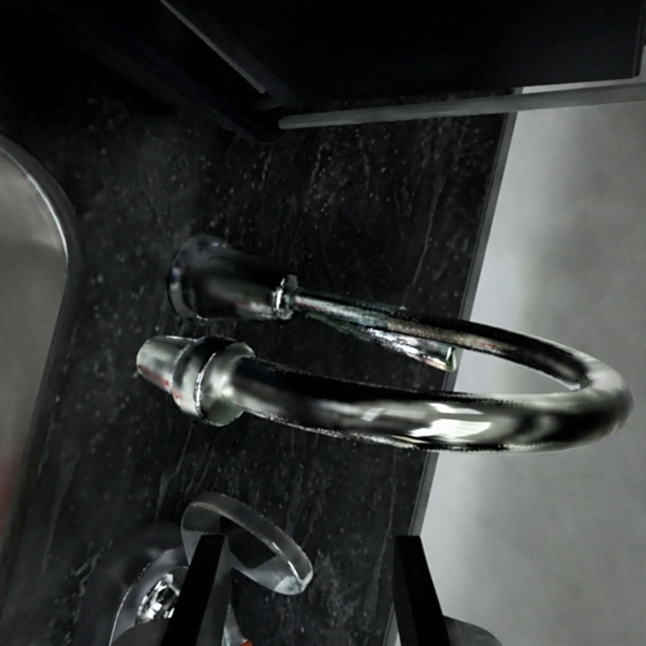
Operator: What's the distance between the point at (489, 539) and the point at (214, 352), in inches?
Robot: 7.4 inches
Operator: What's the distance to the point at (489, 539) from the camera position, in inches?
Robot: 8.1 inches
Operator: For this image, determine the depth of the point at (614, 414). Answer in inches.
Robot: 2.9 inches
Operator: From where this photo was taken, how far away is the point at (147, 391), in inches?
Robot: 7.8 inches
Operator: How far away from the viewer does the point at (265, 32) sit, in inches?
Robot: 4.0 inches
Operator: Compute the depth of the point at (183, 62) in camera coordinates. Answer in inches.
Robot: 6.6 inches
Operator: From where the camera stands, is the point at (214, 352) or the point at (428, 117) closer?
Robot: The point at (214, 352)
